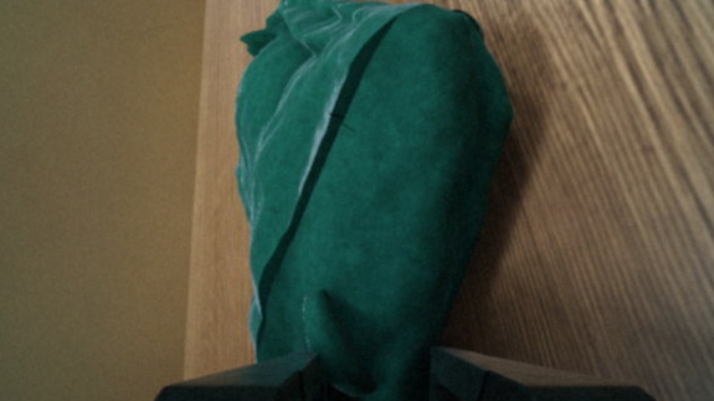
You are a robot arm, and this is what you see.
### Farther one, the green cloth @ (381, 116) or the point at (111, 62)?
point at (111, 62)

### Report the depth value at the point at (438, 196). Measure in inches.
4.9

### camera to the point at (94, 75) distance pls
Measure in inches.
22.0

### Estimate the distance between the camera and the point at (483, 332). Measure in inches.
6.0

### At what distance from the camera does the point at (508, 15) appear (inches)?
6.4

